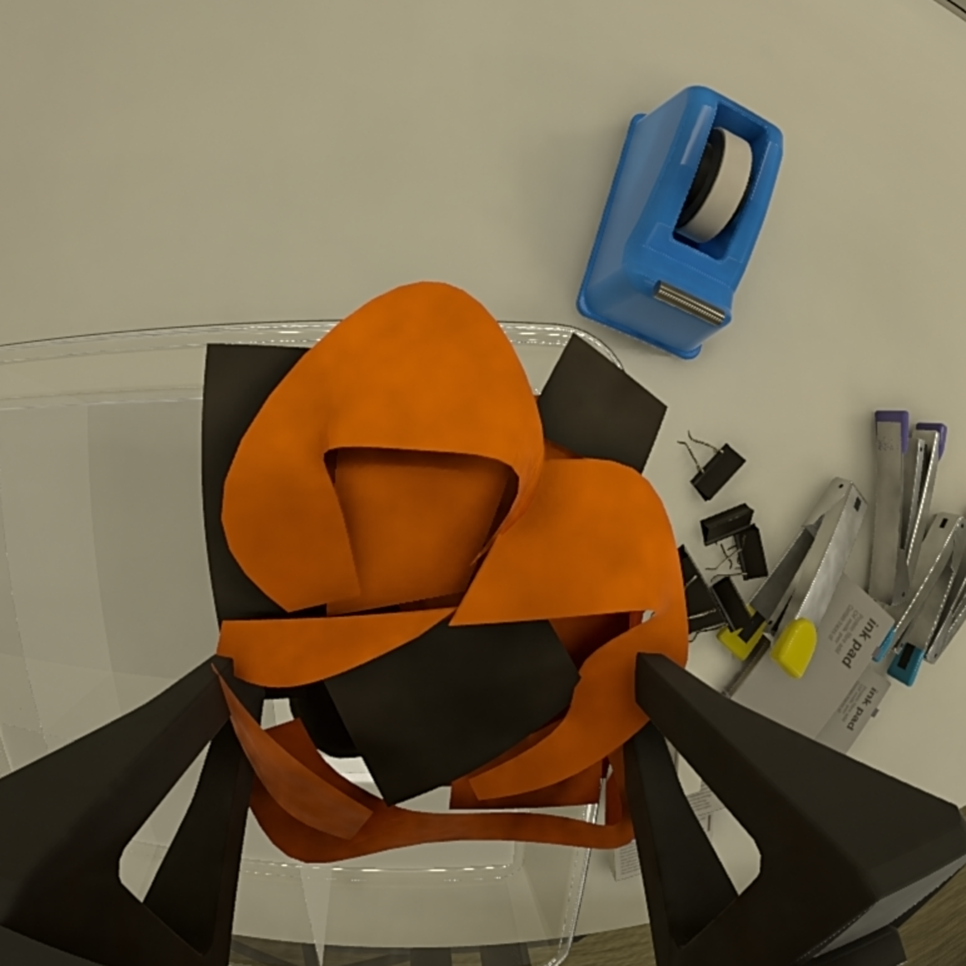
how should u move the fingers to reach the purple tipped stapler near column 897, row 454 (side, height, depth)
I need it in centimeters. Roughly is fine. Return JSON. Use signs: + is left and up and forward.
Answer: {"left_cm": -21, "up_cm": 0, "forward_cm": 10}
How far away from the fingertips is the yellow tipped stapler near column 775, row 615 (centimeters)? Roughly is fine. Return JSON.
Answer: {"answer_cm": 17}
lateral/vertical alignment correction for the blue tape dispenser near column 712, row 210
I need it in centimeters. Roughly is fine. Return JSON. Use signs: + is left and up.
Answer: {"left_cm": -9, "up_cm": 9}
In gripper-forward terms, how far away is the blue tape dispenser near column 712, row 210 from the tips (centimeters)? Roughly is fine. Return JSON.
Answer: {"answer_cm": 9}
